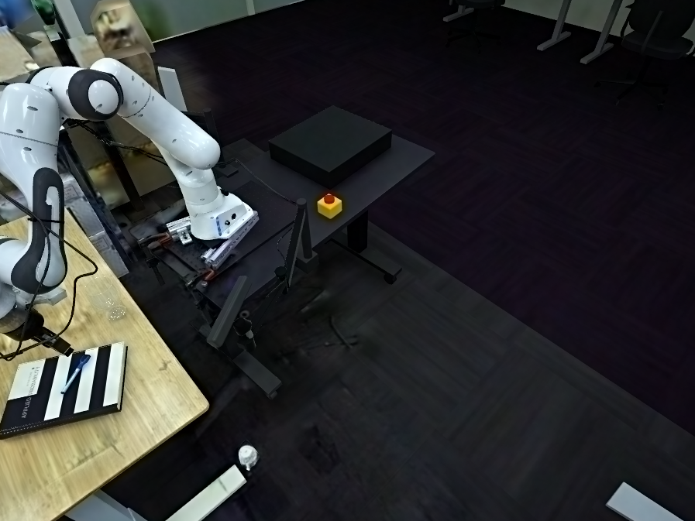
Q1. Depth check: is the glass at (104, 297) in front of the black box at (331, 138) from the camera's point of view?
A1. Yes.

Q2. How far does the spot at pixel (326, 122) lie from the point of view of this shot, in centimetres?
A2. 194.1 centimetres.

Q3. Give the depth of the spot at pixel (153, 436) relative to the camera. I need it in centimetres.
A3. 109.3 centimetres.

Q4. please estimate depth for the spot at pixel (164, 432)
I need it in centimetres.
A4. 110.0 centimetres.

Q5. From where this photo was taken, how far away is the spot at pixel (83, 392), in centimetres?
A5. 115.2 centimetres.

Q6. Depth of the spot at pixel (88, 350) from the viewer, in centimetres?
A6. 124.6 centimetres.

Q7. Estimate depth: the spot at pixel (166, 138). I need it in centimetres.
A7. 115.4 centimetres.

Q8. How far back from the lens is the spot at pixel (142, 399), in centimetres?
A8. 116.5 centimetres.

